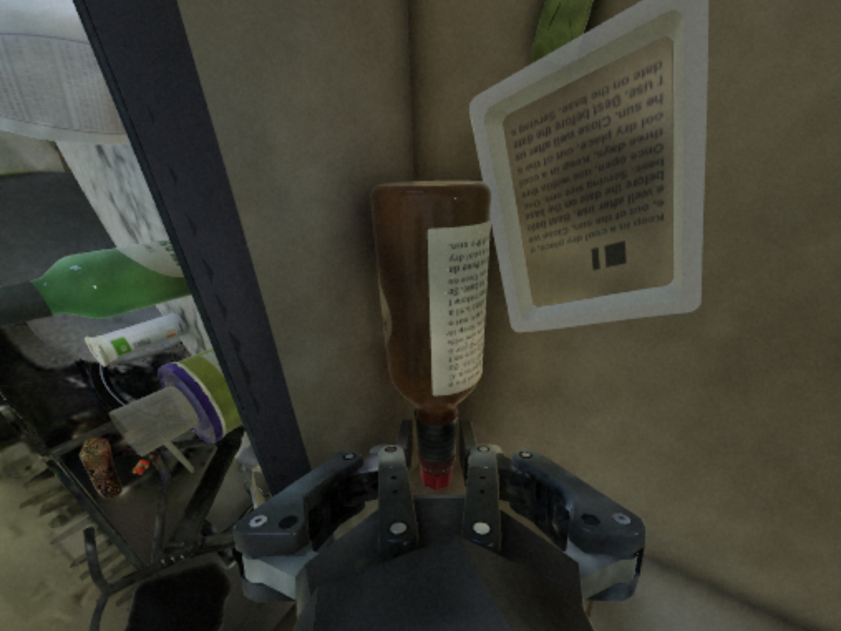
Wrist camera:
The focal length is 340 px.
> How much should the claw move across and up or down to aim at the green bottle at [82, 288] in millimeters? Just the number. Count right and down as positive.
(-249, -86)
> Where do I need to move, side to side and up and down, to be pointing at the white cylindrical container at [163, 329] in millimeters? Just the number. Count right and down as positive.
(-319, -36)
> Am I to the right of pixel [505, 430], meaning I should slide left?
nope
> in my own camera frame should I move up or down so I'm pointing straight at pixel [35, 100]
up
